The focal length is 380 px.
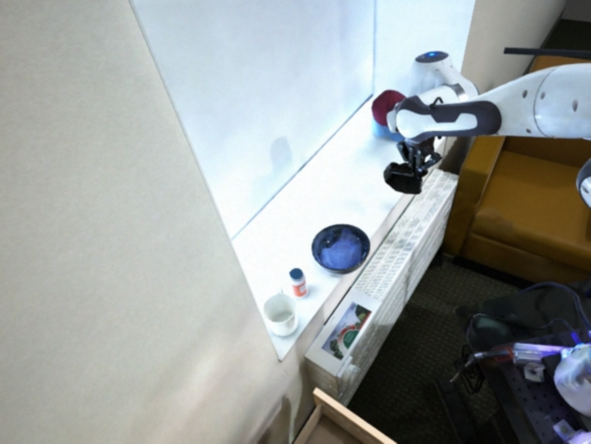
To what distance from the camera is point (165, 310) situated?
0.592m

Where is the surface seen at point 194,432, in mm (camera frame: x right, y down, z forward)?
(-219, 455, 814)

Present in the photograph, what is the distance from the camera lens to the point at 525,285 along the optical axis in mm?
1881

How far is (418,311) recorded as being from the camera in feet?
6.214

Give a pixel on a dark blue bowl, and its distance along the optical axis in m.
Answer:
(350,251), 1.241 m

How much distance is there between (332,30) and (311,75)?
17.8 cm

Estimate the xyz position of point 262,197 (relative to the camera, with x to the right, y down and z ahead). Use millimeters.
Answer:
(-117, -87, 1342)

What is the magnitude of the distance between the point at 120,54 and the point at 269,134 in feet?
2.850

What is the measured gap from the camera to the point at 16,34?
31.4 centimetres

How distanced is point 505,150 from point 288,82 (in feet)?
4.445

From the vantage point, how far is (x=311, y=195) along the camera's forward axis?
1457 millimetres

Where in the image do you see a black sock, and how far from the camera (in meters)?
(403, 179), 1.160 meters

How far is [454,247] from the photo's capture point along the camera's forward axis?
1.930 metres

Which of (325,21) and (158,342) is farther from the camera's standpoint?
(325,21)

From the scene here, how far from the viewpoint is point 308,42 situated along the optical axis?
1234mm

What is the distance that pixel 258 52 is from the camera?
1069mm

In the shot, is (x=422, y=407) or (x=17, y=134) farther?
(x=422, y=407)

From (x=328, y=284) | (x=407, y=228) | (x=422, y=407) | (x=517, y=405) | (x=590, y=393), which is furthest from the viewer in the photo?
(x=422, y=407)

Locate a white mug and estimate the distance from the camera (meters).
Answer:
(278,311), 1.117 meters

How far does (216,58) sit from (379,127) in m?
0.859
